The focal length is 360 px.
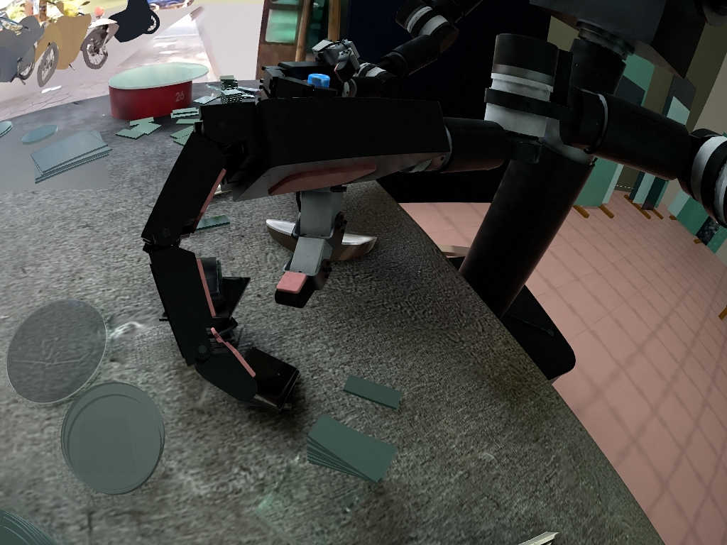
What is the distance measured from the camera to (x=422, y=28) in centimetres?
77.6

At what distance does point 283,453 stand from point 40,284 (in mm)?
400

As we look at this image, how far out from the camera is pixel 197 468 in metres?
0.26

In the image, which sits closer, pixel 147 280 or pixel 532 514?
pixel 532 514

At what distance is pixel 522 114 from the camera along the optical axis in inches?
12.03

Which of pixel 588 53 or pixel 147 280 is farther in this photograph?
pixel 588 53

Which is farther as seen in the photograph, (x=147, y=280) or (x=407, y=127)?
(x=147, y=280)

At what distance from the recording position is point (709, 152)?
25.4cm

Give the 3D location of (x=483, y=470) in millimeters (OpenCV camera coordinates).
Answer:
(122, 203, 311)

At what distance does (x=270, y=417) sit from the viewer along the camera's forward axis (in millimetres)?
316

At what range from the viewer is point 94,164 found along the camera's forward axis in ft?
1.85

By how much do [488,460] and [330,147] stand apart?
33.2cm

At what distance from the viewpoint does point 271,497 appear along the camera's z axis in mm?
260

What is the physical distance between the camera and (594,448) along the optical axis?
342 mm

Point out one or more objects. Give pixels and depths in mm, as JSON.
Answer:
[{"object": "round glass disc", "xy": [63, 362], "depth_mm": 284}, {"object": "glass sheet", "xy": [57, 155], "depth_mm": 535}, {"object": "small glass disc", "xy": [124, 425], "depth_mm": 253}, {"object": "dark green strip", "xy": [383, 396], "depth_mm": 353}, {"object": "round glass plate", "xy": [143, 76], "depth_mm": 735}]

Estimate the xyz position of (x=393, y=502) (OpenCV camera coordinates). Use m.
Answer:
(0.027, 0.209, 0.276)

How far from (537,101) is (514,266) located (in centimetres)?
50.8

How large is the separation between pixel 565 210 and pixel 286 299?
0.62 meters
